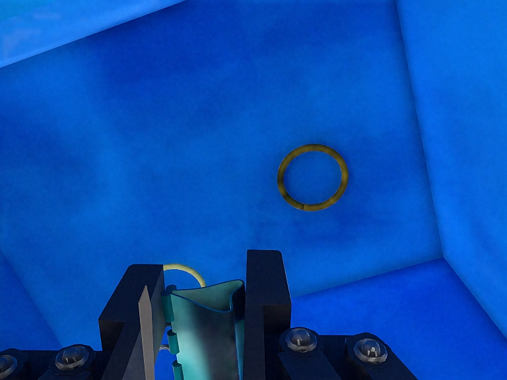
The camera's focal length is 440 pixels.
Input: Is the dark yellow rubber band @ (331, 152) further left than the gripper is? Answer in JSON.
Output: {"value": false}
Input: Report fingertip-to-pale yellow rubber band @ (188, 268) range. Answer in meters. Roughly is fine. Answer in JSON.
Output: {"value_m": 0.04}
Input: Going 0.02 metres along the direction the fingers point: short of the dark yellow rubber band @ (331, 152) still? Answer in JSON.
Output: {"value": true}
